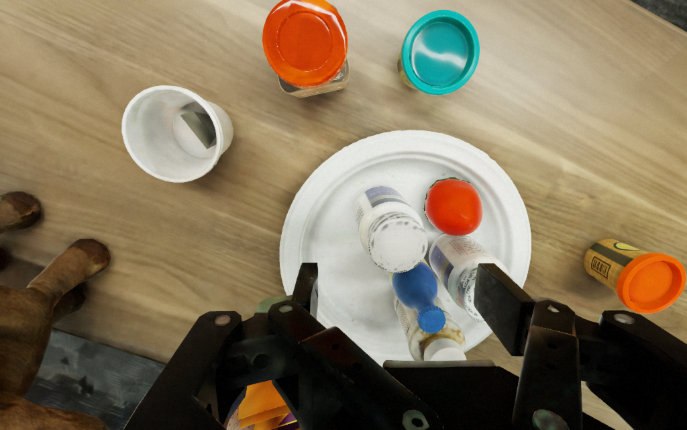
[request] More than 5 inches between the camera and the white cup at (x=145, y=134)?
[reply] Yes.
[request] How far does point (x=201, y=267) lie from the point of view of this shot?
[reply] 12.9 inches.
[request] Camera distance of point (x=35, y=419)?
[reply] 7.9 inches.
